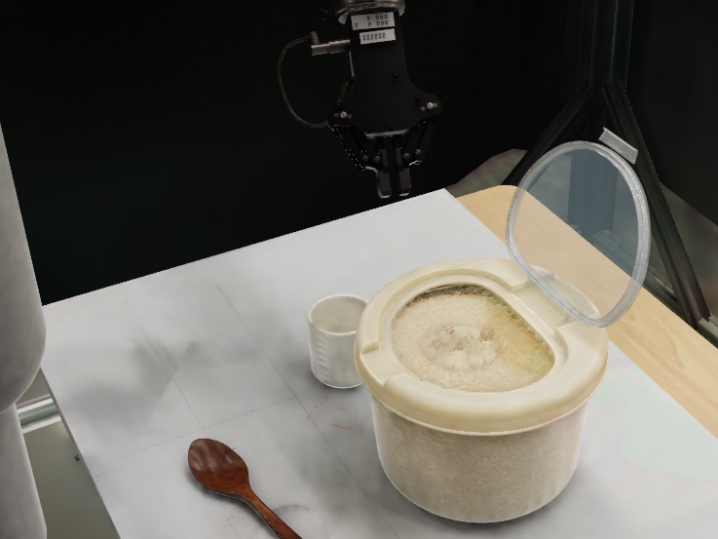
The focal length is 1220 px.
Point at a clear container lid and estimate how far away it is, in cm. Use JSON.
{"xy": [559, 273], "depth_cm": 97.8}
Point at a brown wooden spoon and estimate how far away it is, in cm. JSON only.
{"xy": [219, 460], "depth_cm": 104.9}
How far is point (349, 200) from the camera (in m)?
2.494
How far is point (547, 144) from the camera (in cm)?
228.2
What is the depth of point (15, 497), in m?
0.641
